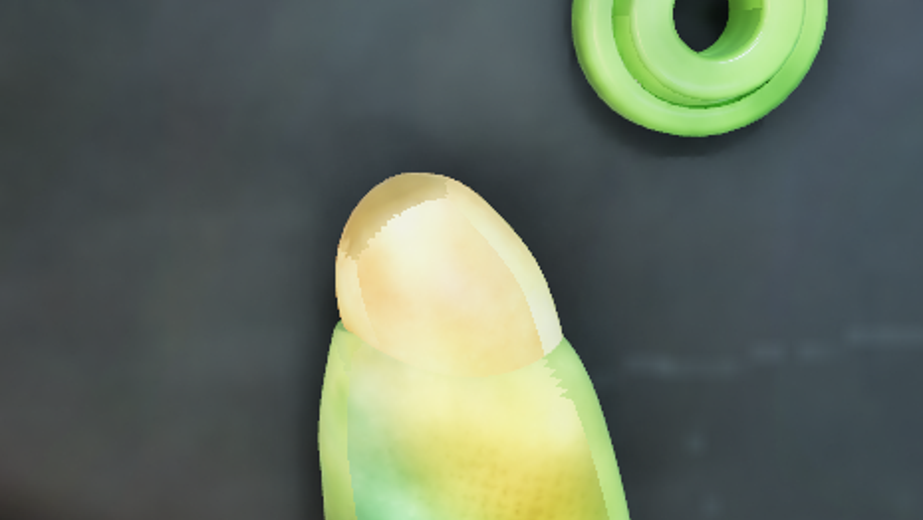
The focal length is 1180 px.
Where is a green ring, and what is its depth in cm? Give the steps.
Location: (731, 88)
Edge pixels: (572, 8), (827, 8)
Apparent span = 827 - 572 = 255 px
Actual span: about 3.5 cm
Distance = focal length * actual span / apparent span = 1180 * 3.5 / 255 = 16.2 cm
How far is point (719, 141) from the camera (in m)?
0.175
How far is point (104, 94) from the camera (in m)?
0.174
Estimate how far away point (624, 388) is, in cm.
18.3
